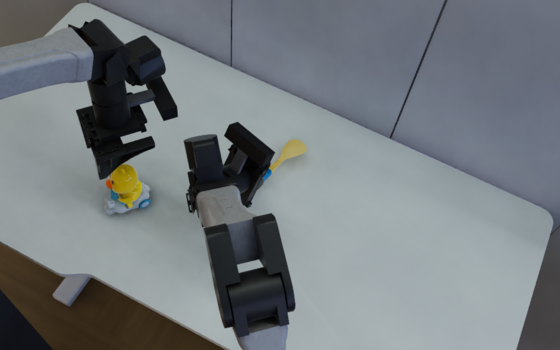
Of the spot at 186,73 and the yellow duck toy at 125,196, the more remote from the camera is the spot at 186,73.
Measured in 3D, the distance from the spot at 472,241 to the yellow utensil at 288,151 is 0.41 m.
The photo places the spot at 182,158 at a depth of 1.26 m.
The yellow utensil at 288,151 lies at roughly 1.24 m from the camera.
